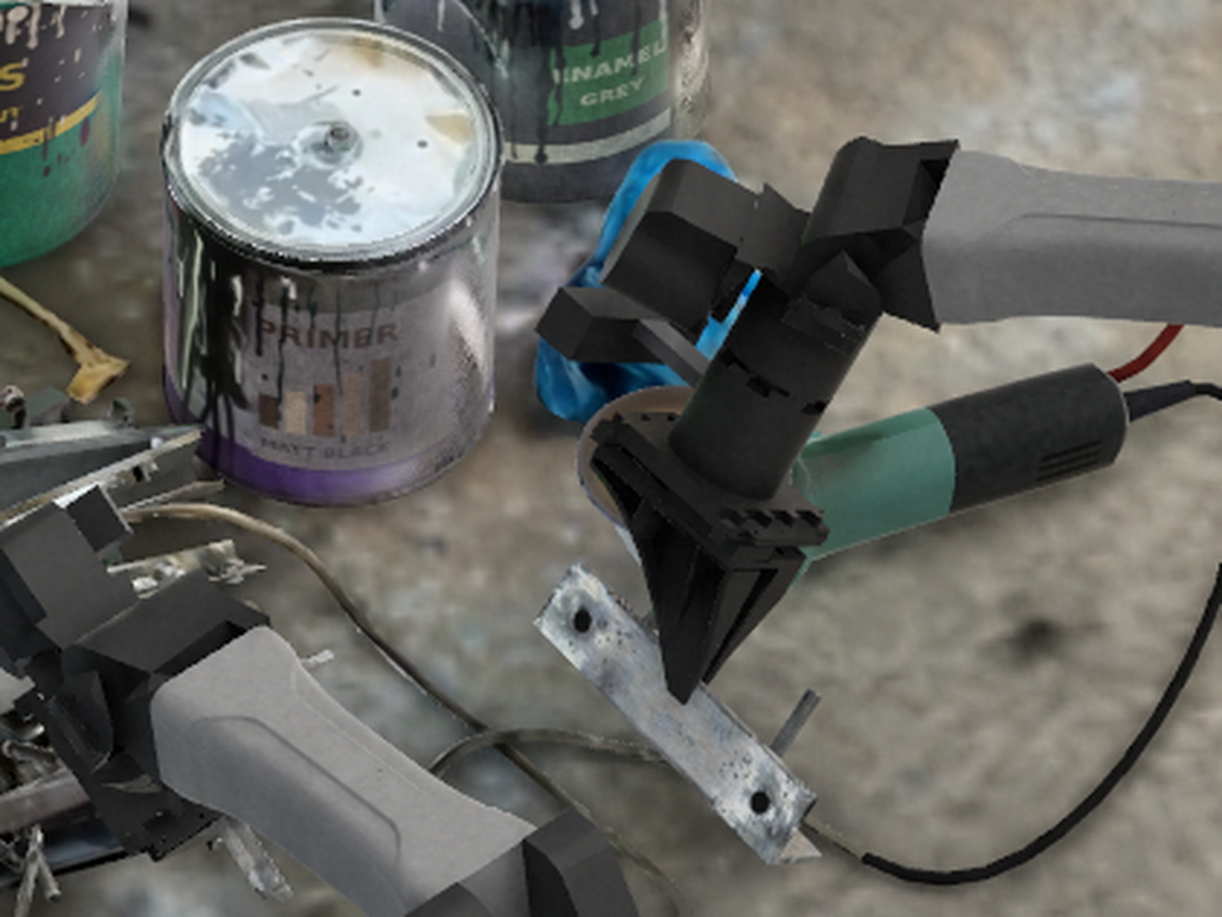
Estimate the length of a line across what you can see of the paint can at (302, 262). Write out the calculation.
Actual size ~ 16.4 cm
Endpoints: (163, 262), (495, 262)
Size in pixels = 495 - 163 = 332 px
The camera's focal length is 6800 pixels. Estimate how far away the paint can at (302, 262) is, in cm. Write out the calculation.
Distance = focal length * actual size / size in pixels = 6800 * 16.4 / 332 = 335.9 cm
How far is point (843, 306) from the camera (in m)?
3.038
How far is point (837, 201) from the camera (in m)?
3.033
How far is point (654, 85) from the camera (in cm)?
350.8
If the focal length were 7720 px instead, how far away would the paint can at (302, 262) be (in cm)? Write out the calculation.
Distance = focal length * actual size / size in pixels = 7720 * 16.4 / 332 = 381.3 cm
